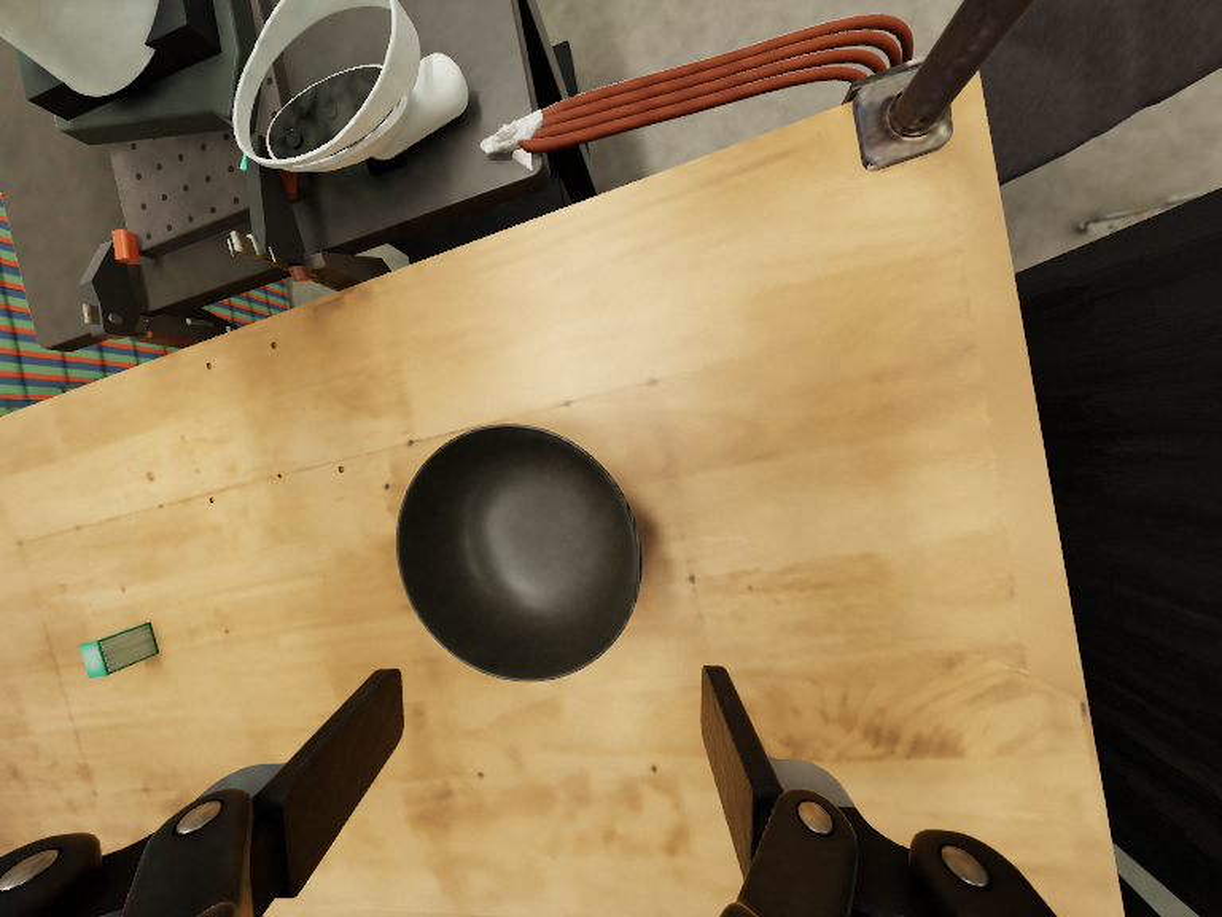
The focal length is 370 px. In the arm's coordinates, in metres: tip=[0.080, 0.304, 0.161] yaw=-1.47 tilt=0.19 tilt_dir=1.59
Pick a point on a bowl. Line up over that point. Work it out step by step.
Bowl: pixel (482, 583)
Going straight down, the gripper lands at: (627, 535)
Offset right in the image ≈ -0.118 m
Offset up in the image ≈ -0.048 m
Image right, in the arm's axes = (cos(yaw), sin(yaw)) = (cos(-1.47), sin(-1.47)) = (0.101, -0.995)
Image up, in the arm's axes = (-sin(yaw), cos(yaw)) = (0.995, 0.101)
Move = offset right × image right + offset up × image up = -0.118 × (0.101, -0.995) + (-0.048) × (0.995, 0.101) = (-0.060, 0.113) m
New position = tip + move = (0.080, 0.304) + (-0.060, 0.113) = (0.020, 0.417) m
Distance to move = √((-0.060)² + 0.113²) = 0.128 m
Lined up already (within 0.02 m)? 0.128 ≥ 0.02, so no
